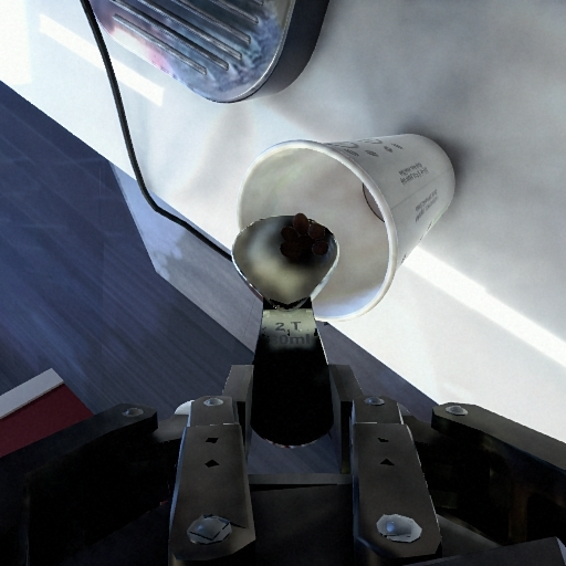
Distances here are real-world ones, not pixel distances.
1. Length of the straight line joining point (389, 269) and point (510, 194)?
About 115 mm.
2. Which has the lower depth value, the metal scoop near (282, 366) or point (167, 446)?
Point (167, 446).
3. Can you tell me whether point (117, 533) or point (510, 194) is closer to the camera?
Point (117, 533).
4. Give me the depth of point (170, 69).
About 338 mm.
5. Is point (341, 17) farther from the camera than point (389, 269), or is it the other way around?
Point (341, 17).
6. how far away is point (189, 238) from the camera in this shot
About 1864 mm.
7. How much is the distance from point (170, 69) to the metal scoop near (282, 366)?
About 261 mm.
